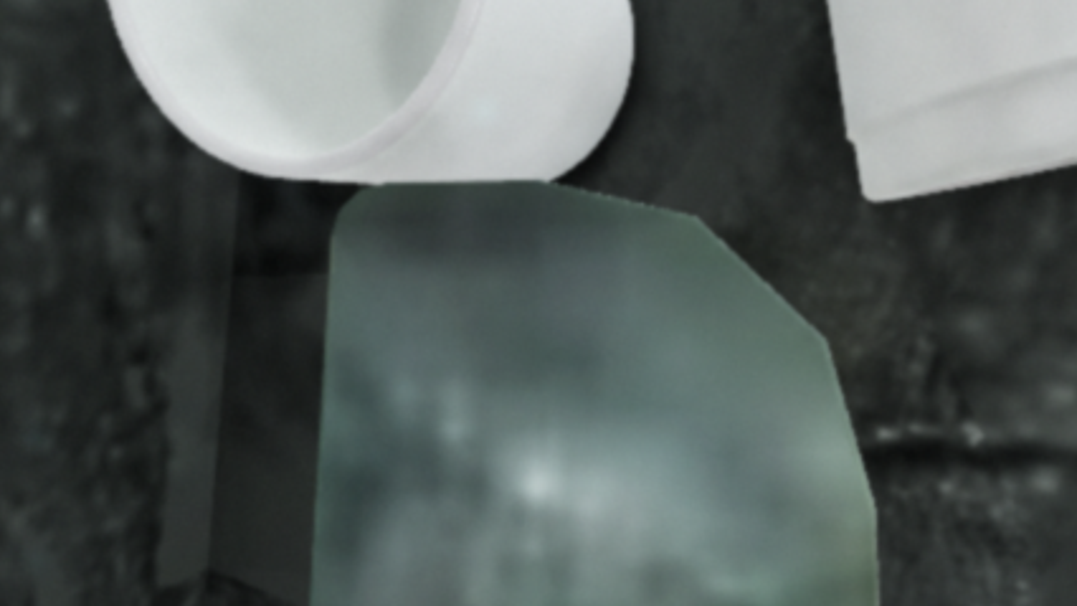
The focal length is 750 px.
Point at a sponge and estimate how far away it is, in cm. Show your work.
Pixel: (698, 526)
Edge pixels: (312, 579), (876, 579)
Size in the image = 876 - 312 = 564 px
True size: about 6.5 cm
Depth = focal length * true size / size in the image = 750 * 6.5 / 564 = 8.6 cm
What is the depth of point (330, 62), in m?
0.19
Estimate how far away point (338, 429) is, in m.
0.09
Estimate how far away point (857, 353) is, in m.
0.19
